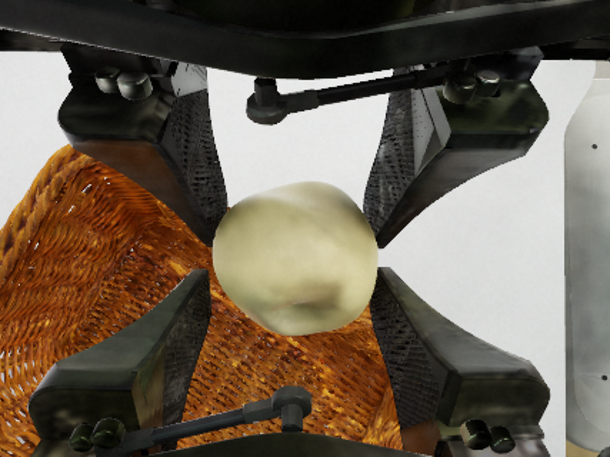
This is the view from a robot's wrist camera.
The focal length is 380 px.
depth at the pale yellow lumpy food at pixel (317, 279) - 111mm.
the spot at pixel (439, 40) camera range - 65mm.
the spot at pixel (389, 107) depth - 125mm.
far object the spot at pixel (583, 337) vs the spot at pixel (562, 134) - The spot at pixel (583, 337).
the spot at pixel (423, 406) z distance from camera - 102mm.
line length the pale yellow lumpy food at pixel (317, 279) to the spot at pixel (583, 337) - 521mm.
the spot at pixel (607, 342) range from camera - 483mm.
viewer distance to the spot at pixel (567, 376) - 479mm.
